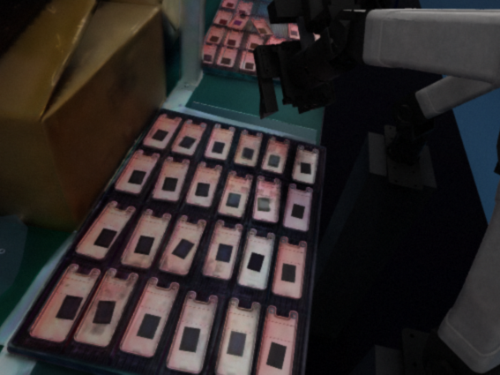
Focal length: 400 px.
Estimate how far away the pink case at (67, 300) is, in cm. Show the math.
Actual size ≈ 9.2 cm
Endpoints: (44, 340), (83, 274)
Size in the image = sqrt((83 - 44)^2 + (340 - 274)^2) = 77 px
Distance = focal length * actual size / size in the image = 400 * 9.2 / 77 = 47.8 cm
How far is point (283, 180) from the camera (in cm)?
73.2
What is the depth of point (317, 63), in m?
0.522
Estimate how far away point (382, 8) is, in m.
0.698
